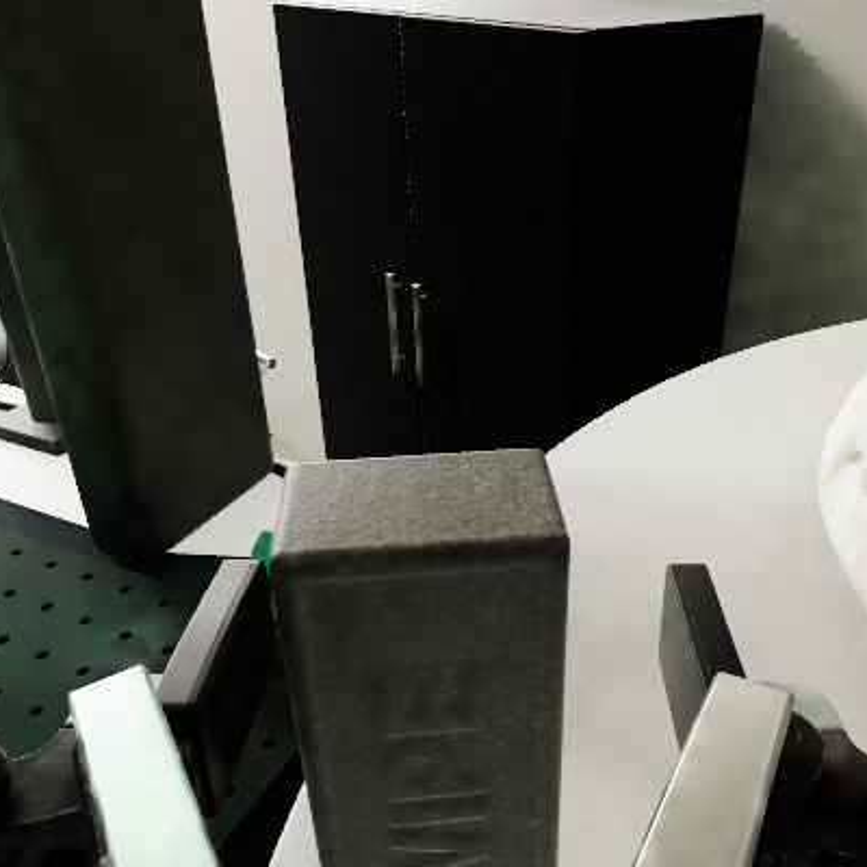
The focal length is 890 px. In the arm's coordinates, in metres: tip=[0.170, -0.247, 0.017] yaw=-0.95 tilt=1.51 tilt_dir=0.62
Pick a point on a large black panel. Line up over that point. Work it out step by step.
Large black panel: pixel (170, 399)
Going straight down, the gripper lands: below the image
Offset right in the image ≈ -0.168 m
Offset up in the image ≈ 0.277 m
Image right, in the arm's axes = (cos(yaw), sin(yaw)) = (cos(-0.95), sin(-0.95)) = (0.582, -0.813)
Image up, in the arm's axes = (-sin(yaw), cos(yaw)) = (0.813, 0.582)
Move = offset right · image right + offset up · image up = -0.168 · (0.582, -0.813) + 0.277 · (0.813, 0.582) = (0.127, 0.298) m
New position = tip + move = (0.170, -0.247) + (0.127, 0.298) = (0.297, 0.051) m
Length of the move = √(0.127² + 0.298²) = 0.324 m
Already lined up (within 0.02 m)? 0.324 ≥ 0.02, so no
